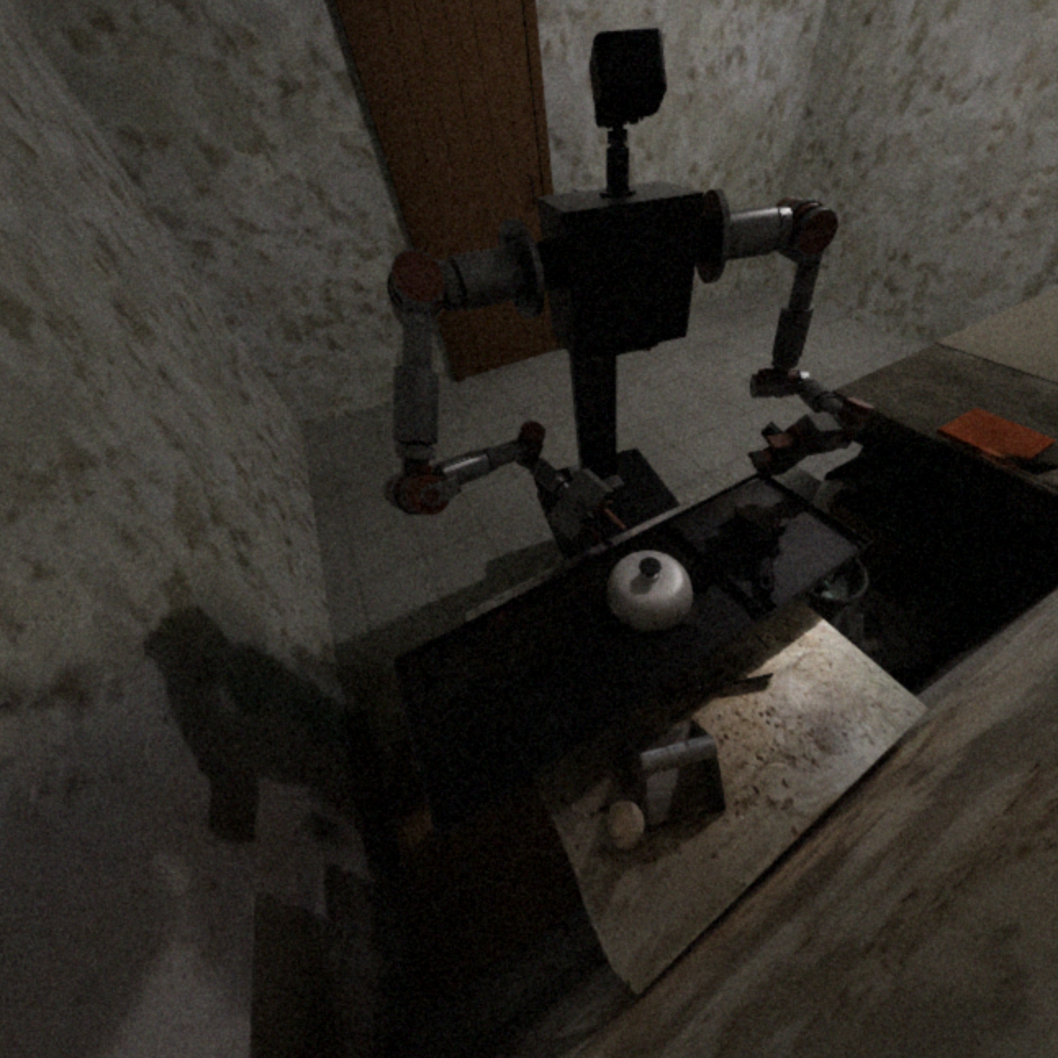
(1) Judging by the image, how wide do you think the metal burger press at (673,783) is? Round it. Tell me briefly.
Solution: Maybe 5 inches.
(2) Would the round hollow dome at (652,600) make it through a 4.5 inches-wide passage? (yes/no)
Solution: No.
(3) depth check: the orange brown rectangular block at (999,443) vs the metal burger press at (673,783), which is farther
Tell me briefly.
Solution: The orange brown rectangular block, it's more distant.
(4) How far off is the black flat griddle at (493,680) from whoever took this picture? Round it. Tell me briefly.
Solution: It's roughly 26 inches from the lens.
